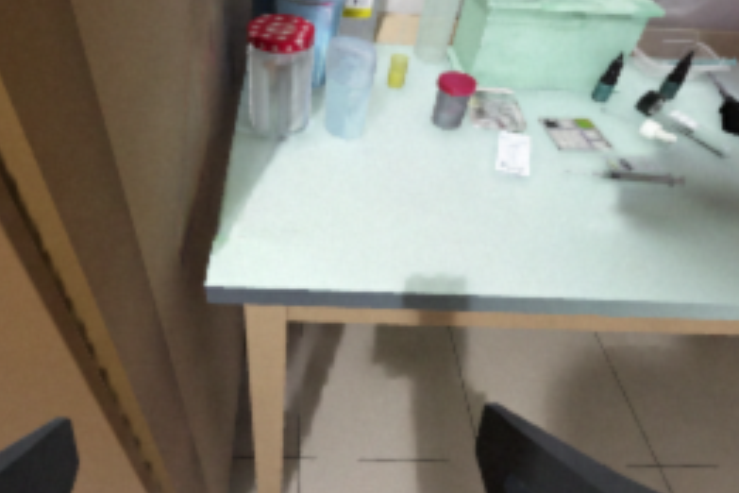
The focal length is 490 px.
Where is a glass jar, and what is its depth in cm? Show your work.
Pixel: (270, 114)
Edges: (281, 53), (281, 136)
Apparent size = 136 − 53 = 83 px
True size ≈ 9.7 cm
Depth = focal length × true size / apparent size = 490 × 9.7 / 83 = 57.3 cm
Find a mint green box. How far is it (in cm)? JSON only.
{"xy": [519, 52], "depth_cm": 69.0}
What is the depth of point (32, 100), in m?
0.209
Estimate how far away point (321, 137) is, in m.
0.616
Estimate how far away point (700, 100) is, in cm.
73.5
